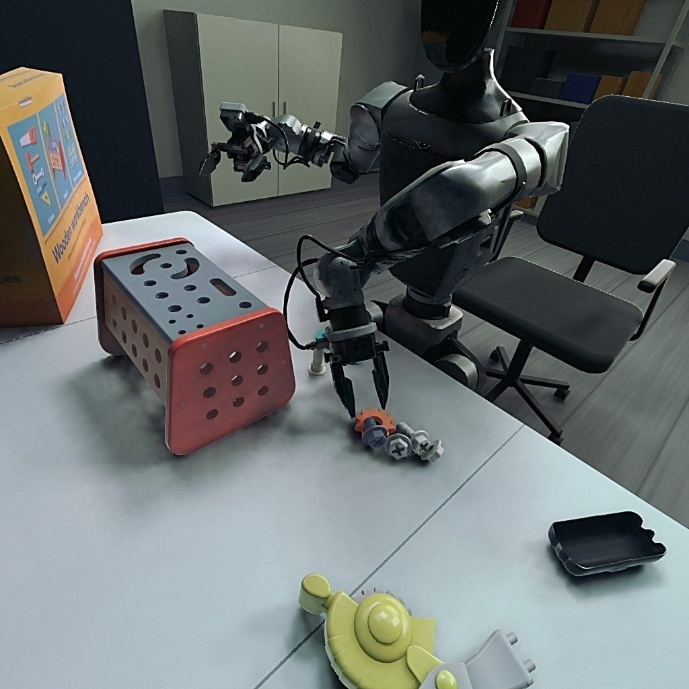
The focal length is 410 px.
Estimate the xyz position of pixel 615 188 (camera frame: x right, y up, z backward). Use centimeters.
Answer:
(94.8, 54.5, -145.1)

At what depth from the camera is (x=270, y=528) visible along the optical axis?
434 mm

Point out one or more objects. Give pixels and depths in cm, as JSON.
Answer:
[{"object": "white toy bolt", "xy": [395, 448], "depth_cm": 50.9}, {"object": "office chair", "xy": [629, 169], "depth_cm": 141.1}, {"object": "toy saw", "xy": [380, 634], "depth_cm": 32.6}, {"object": "black container", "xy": [569, 541], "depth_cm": 45.4}, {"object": "toy workbench", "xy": [171, 321], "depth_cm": 45.0}, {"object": "grey bolt", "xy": [375, 435], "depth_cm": 51.5}]

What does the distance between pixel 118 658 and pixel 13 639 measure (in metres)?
0.088

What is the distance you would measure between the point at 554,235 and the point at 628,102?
1.522 feet

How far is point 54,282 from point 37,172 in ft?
0.524

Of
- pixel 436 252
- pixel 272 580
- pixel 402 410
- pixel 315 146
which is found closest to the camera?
pixel 272 580

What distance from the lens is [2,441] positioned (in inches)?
19.20

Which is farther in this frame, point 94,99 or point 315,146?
point 94,99

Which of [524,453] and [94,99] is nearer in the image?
[524,453]

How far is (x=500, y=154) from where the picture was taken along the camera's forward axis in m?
0.404

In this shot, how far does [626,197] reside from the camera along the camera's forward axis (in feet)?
4.704

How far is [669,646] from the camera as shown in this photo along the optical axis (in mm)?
382

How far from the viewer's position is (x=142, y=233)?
3.266 feet

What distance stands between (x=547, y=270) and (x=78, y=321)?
1585 millimetres

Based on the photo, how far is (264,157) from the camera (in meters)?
0.773

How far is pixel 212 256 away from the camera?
3.065ft

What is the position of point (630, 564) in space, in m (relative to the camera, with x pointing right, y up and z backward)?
(0.290, -0.224, -0.421)
